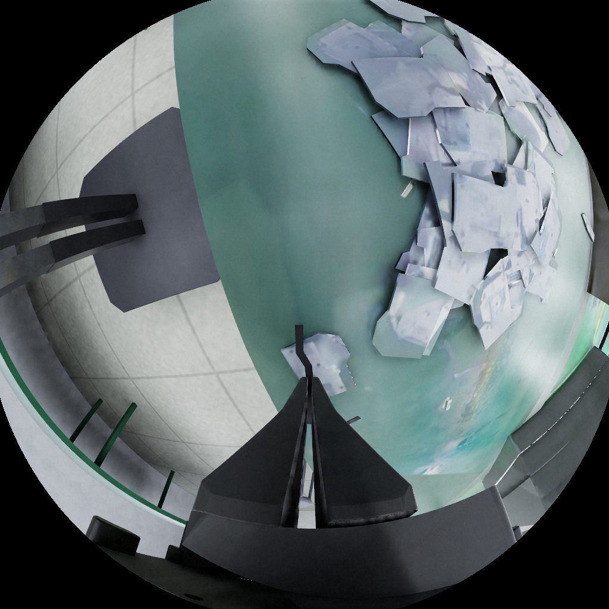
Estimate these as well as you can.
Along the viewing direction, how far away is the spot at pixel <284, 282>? Its depth is about 109 mm.
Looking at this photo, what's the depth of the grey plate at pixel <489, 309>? Approximately 99 mm.
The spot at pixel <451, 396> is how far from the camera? Maybe 148 mm.
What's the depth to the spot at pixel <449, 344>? The depth is 124 mm.
